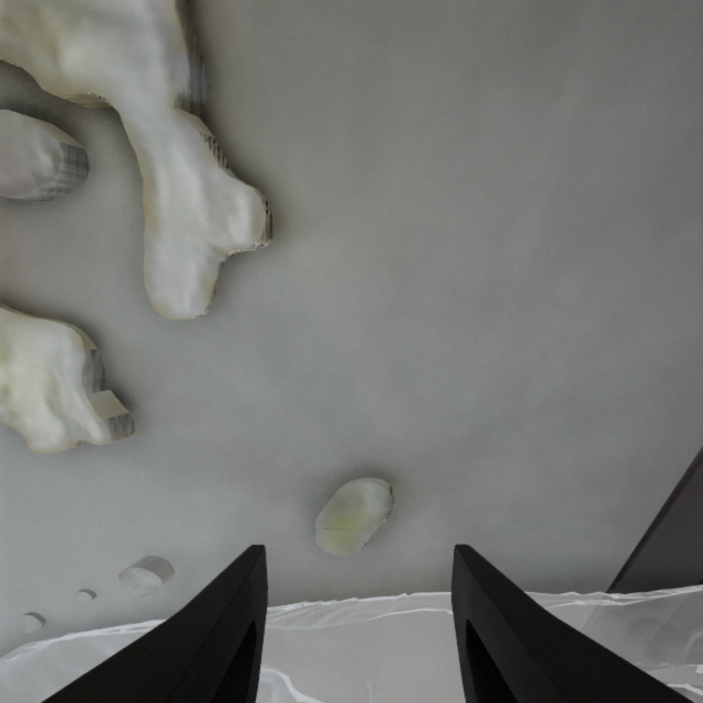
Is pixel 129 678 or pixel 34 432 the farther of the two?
pixel 34 432

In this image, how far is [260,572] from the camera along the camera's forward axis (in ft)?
0.367

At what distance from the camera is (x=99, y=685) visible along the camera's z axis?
6.5 cm

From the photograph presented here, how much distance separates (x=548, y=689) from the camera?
0.219 ft

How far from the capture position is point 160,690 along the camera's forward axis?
0.064 metres

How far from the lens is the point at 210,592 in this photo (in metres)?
0.092

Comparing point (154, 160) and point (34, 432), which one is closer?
point (154, 160)

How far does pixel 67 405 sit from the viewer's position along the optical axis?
0.372 ft

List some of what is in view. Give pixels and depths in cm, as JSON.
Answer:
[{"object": "cabbage shred", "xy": [357, 517], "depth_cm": 13.4}]

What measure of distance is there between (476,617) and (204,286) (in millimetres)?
74

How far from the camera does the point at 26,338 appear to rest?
10.5cm

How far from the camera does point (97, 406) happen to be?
0.110m

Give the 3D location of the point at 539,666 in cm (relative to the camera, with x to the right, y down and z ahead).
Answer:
(2.3, 3.9, 7.0)

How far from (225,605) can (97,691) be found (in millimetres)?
25

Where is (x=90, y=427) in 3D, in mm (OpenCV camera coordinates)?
(-52, 15, 113)

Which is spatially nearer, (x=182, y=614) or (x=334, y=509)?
(x=182, y=614)

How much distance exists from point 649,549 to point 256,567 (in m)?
0.100
